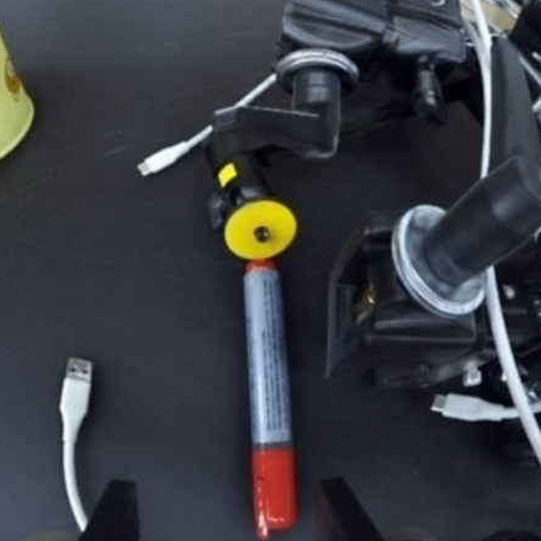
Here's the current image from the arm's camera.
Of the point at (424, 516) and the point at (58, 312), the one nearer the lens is the point at (424, 516).
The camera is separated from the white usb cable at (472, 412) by 168 mm.
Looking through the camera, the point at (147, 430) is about 178 mm away.
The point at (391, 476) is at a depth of 181 mm.
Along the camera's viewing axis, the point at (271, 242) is 195 mm out.
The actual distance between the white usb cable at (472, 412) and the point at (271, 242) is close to 125 mm.
